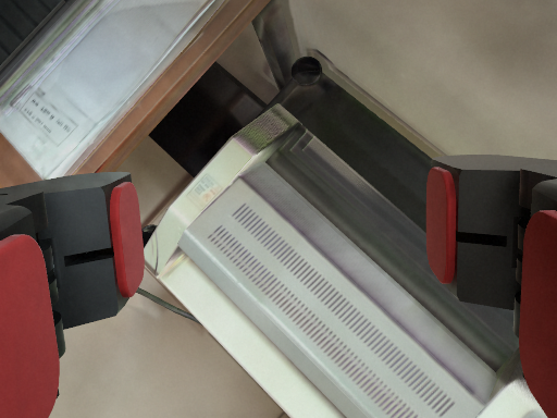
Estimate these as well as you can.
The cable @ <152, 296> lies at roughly twenty-three inches from the camera.
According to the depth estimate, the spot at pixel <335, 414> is twenty-one inches from the camera.
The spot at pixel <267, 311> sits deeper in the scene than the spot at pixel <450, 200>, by fifteen inches.
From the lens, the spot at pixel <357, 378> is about nineteen inches away.
